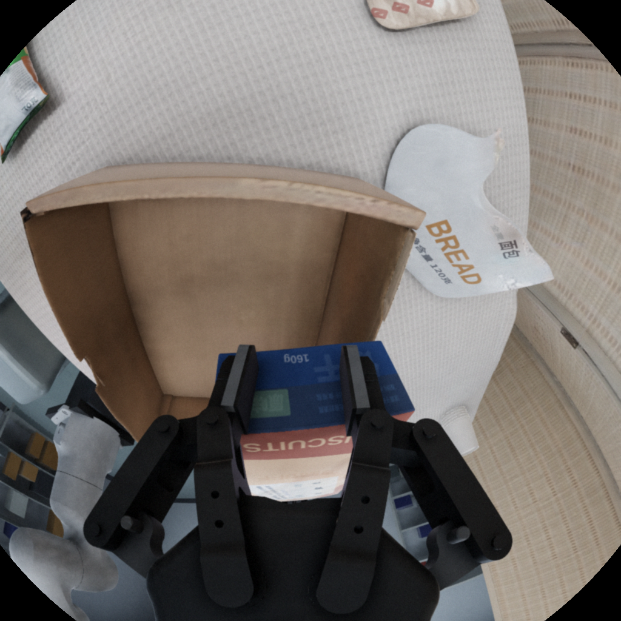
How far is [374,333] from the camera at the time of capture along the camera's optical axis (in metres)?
0.18

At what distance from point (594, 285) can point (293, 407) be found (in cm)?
52.0

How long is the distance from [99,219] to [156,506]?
0.787 ft

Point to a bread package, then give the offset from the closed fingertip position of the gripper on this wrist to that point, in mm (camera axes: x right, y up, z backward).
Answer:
(440, 154), offset (117, 159, -58)

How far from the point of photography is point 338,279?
0.26 meters

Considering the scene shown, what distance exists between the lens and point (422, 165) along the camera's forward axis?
0.20m

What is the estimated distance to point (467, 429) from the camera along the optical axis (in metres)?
0.51

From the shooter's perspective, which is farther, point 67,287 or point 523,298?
point 523,298

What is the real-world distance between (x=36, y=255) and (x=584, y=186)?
0.70m

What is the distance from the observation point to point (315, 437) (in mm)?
116

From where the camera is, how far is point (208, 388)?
0.38 m

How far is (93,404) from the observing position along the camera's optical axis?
406 mm

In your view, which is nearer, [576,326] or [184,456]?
[184,456]

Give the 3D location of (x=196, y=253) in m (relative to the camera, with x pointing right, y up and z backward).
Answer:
(-0.114, 0.056, -0.246)

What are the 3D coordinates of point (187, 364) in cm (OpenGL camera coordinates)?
(-17.3, -7.6, -34.3)

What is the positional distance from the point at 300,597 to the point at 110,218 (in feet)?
1.00

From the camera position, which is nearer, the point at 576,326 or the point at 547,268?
the point at 547,268

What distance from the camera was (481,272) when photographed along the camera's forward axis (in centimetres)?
24.9
